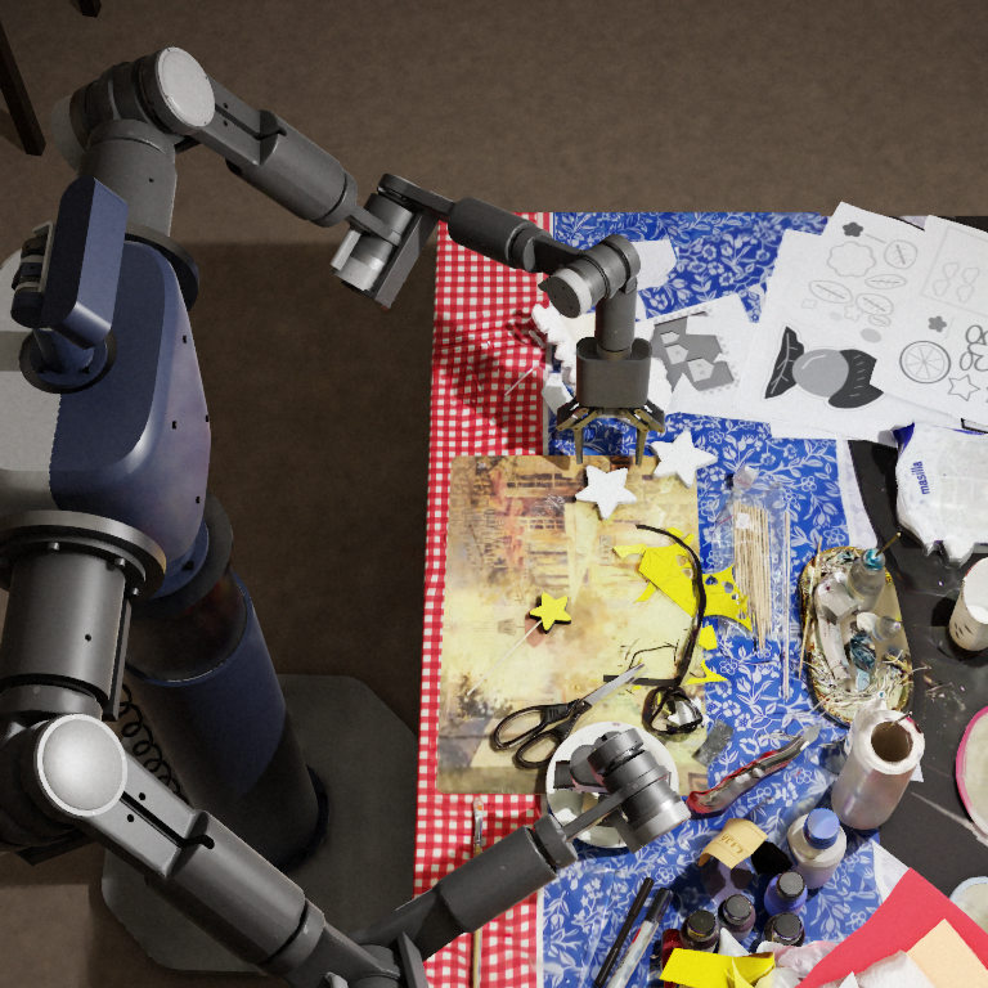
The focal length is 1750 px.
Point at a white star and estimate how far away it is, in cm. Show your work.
Pixel: (610, 484)
Edges: (580, 491), (635, 496)
Apparent size = √((635 - 580)² + (496 - 491)²) = 55 px
True size ≈ 7.0 cm
Depth = focal length × true size / apparent size = 1750 × 7.0 / 55 = 222.7 cm
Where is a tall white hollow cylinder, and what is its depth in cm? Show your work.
Pixel: (893, 740)
Edges: (849, 753), (908, 783)
Apparent size = √((908 - 849)² + (783 - 753)²) = 66 px
True size ≈ 7.0 cm
Depth = focal length × true size / apparent size = 1750 × 7.0 / 66 = 185.6 cm
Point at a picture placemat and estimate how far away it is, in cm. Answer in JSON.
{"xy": [506, 502], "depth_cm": 225.7}
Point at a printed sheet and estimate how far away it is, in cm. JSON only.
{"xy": [831, 337], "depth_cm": 236.8}
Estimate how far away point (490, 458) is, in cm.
228.9
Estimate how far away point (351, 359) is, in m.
3.267
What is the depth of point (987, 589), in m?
2.138
